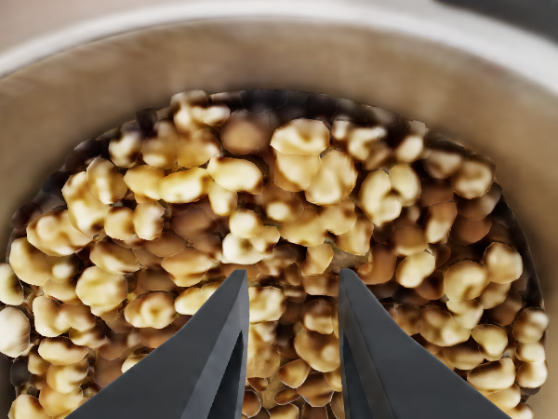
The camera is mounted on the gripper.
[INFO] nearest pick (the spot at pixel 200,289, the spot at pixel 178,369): the spot at pixel 178,369
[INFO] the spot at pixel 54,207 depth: 17.1 centimeters
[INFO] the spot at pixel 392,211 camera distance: 16.1 centimeters
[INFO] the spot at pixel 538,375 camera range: 18.7 centimeters
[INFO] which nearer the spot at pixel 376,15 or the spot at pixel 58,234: the spot at pixel 376,15
